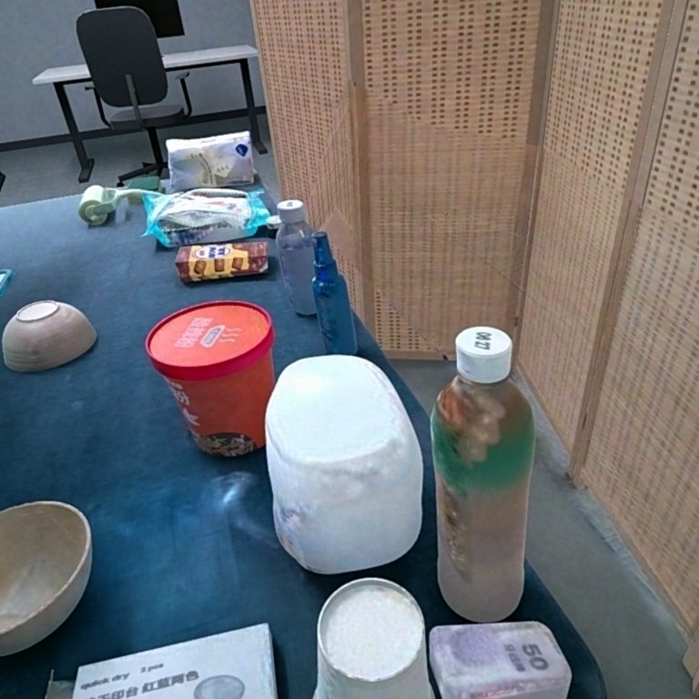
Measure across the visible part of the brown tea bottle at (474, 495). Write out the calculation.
Physical span ≈ 5.6 cm
Opposite edges: (436, 495), (528, 495)
Span in pixels = 528 - 436 = 92 px
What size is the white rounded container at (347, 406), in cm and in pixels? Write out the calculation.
Physical span ≈ 16.4 cm
Opposite edges: (333, 355), (357, 569)
Span in pixels = √((357 - 333)² + (569 - 355)²) = 215 px
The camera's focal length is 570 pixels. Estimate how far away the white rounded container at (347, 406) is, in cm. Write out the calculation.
Distance = focal length × physical span / span in pixels = 570 × 16.4 / 215 = 43.5 cm
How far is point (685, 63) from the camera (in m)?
0.912
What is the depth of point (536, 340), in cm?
166.5
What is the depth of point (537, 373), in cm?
168.2
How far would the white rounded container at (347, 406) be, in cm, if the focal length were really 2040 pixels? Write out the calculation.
Distance = focal length × physical span / span in pixels = 2040 × 16.4 / 215 = 155.6 cm
